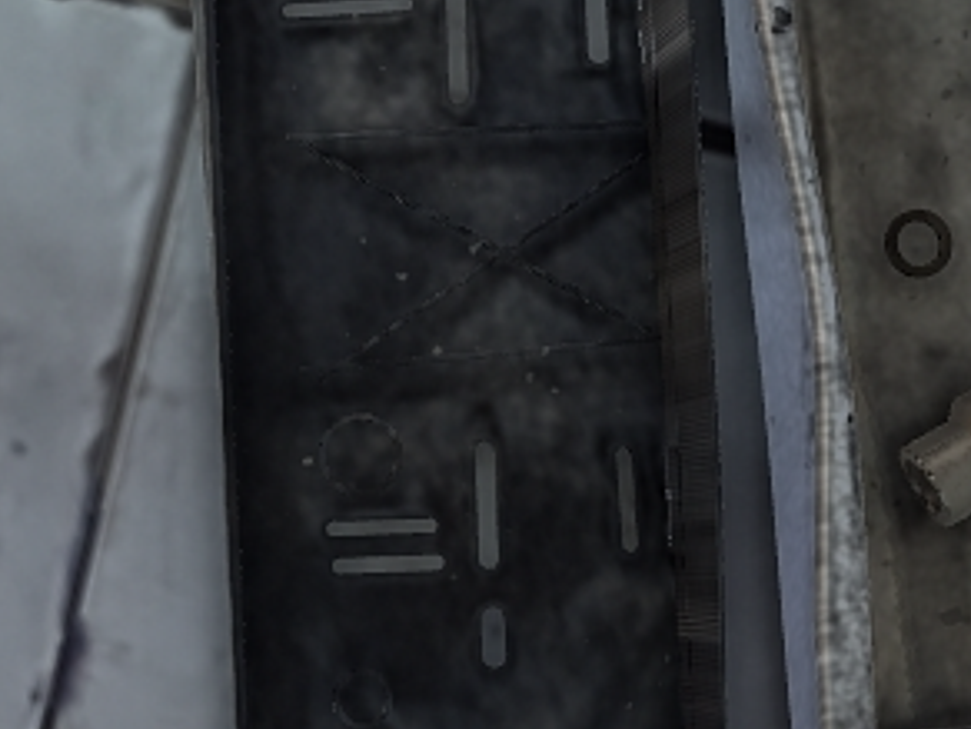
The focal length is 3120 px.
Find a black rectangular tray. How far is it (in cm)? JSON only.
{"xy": [547, 287], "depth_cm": 79.8}
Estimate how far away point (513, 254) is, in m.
0.795
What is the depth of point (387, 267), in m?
0.792
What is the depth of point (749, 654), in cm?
79.9
